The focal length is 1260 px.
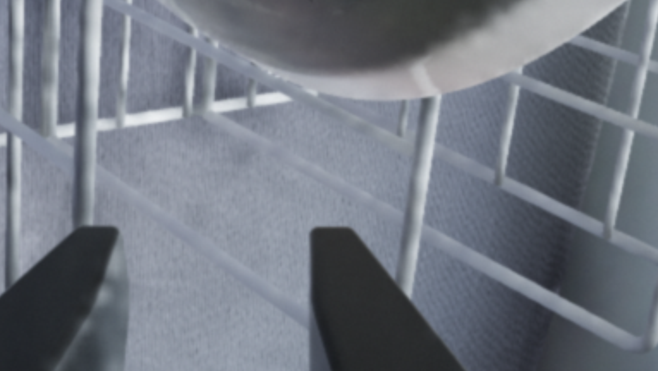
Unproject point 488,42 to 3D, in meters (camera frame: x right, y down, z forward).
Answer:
(0.017, -0.015, 0.131)

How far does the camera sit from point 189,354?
0.323 meters

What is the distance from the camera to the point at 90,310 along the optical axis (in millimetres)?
100

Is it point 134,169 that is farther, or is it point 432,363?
point 134,169

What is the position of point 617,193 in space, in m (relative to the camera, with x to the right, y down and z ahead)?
(0.056, 0.001, 0.245)

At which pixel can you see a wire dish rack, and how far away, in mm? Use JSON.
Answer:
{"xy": [18, 133], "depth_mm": 172}

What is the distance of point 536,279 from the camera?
41.1 centimetres

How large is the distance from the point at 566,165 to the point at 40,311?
1.036 ft

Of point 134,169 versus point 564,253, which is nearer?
point 134,169

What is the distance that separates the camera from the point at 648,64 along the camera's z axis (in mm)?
237

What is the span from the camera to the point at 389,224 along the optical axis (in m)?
0.354

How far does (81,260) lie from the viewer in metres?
0.107

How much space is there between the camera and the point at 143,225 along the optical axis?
0.975ft

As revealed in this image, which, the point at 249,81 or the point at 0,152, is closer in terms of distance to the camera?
the point at 0,152

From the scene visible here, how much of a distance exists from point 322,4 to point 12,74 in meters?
0.059

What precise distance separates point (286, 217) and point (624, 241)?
10.5 cm

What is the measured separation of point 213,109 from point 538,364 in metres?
0.185

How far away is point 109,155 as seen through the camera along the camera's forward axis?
0.930ft
